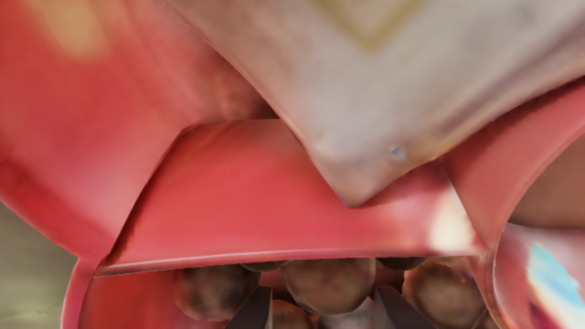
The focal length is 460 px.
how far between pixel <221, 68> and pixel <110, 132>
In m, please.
0.030 metres.
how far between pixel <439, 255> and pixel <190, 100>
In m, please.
0.066 metres.
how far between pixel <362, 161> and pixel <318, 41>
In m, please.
0.023 metres.
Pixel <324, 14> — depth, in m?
0.070 metres.
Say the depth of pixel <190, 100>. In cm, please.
11.1 centimetres.
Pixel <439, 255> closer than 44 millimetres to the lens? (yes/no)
No.
